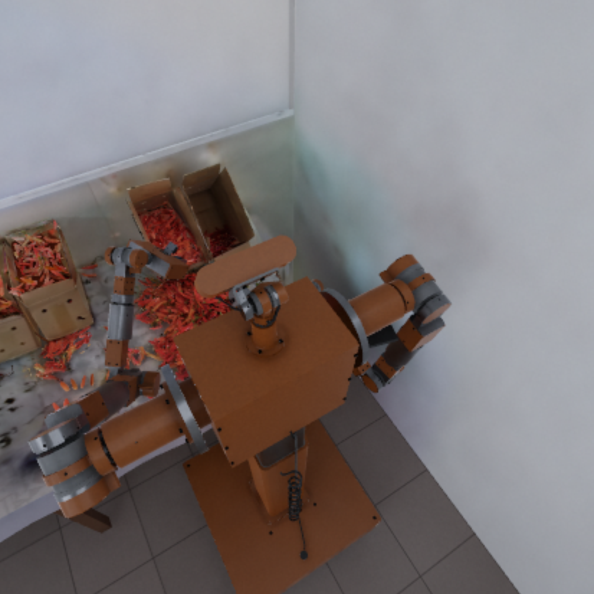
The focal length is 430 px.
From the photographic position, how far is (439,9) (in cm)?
92.4

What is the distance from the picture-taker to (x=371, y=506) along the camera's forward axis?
1609 millimetres

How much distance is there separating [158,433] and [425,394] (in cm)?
122.0

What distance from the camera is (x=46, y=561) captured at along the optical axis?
1705 millimetres

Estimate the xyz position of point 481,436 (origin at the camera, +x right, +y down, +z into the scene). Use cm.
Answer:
(62.0, 47.1, 145.5)

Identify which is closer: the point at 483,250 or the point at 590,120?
the point at 590,120

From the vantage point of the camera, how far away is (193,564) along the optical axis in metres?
1.707

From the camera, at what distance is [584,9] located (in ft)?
2.279

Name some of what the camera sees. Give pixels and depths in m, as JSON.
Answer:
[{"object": "full brown cardboard box", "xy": [46, 307], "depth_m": 1.336}]

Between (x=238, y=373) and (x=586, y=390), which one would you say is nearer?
(x=238, y=373)

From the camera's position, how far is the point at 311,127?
1592mm

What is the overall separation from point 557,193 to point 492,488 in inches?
44.01

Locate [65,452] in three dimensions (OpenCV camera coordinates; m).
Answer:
(-0.358, 0.241, 0.665)

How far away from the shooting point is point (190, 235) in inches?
58.06

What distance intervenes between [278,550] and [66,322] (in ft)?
3.516

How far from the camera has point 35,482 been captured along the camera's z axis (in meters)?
1.188

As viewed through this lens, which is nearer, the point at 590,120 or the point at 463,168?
the point at 590,120

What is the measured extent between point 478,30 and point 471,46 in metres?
0.032
